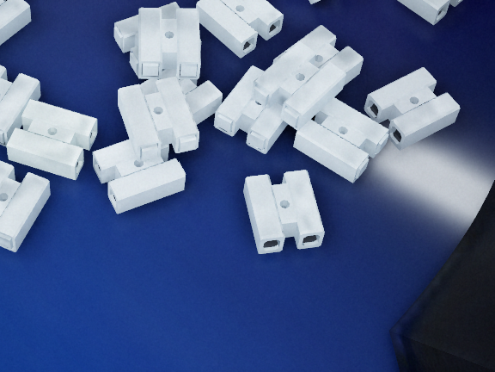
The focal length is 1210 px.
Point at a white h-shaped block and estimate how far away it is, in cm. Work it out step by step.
Location: (400, 102)
Endpoints: (397, 79), (426, 136)
Apparent size = √((426 - 397)² + (136 - 79)²) = 64 px
Physical size ≈ 1.9 cm
Depth = focal length · physical size / apparent size = 1210 · 1.9 / 64 = 35.9 cm
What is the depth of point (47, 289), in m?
0.316
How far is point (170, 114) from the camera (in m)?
0.329
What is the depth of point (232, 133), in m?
0.344
